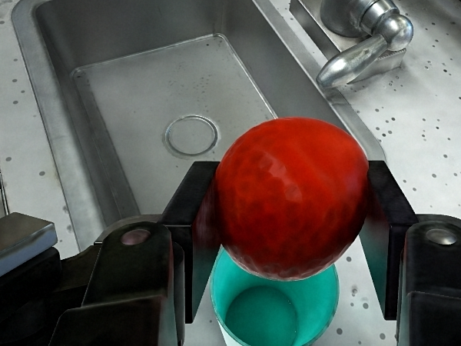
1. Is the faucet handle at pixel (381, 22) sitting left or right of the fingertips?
Right, I think.
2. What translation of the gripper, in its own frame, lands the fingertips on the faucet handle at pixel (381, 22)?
It's 5.9 cm right, 3.1 cm up and 18.9 cm forward in the gripper's frame.
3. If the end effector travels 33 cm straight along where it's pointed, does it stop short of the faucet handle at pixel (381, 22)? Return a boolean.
False
